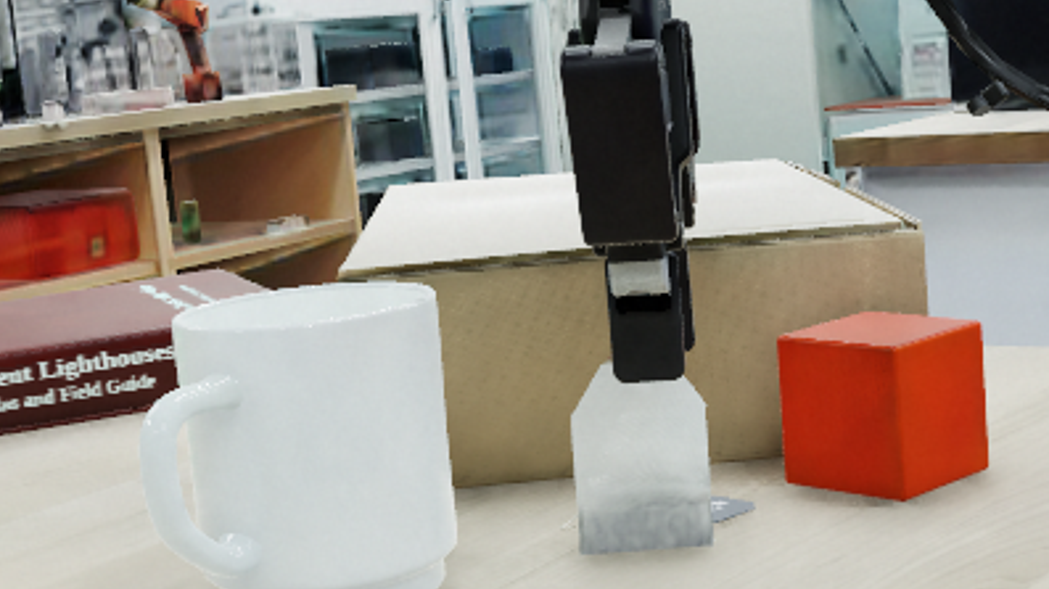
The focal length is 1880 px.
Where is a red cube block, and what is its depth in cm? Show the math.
Location: (912, 410)
Opposite edges: (782, 412), (985, 401)
Apparent size = sqrt((985 - 782)^2 + (412 - 401)^2) = 203 px
Real size: about 6.9 cm
Depth = focal length * real size / apparent size = 1880 * 6.9 / 203 = 63.9 cm
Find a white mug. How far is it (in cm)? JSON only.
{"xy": [355, 489], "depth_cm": 53.3}
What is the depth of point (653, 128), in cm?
51.7
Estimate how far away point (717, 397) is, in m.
0.686
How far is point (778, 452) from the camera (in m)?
0.689
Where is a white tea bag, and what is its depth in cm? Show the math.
Location: (635, 463)
Opposite edges: (573, 460), (707, 451)
Apparent size = sqrt((707 - 573)^2 + (460 - 451)^2) = 134 px
Real size: about 4.2 cm
Depth = focal length * real size / apparent size = 1880 * 4.2 / 134 = 58.9 cm
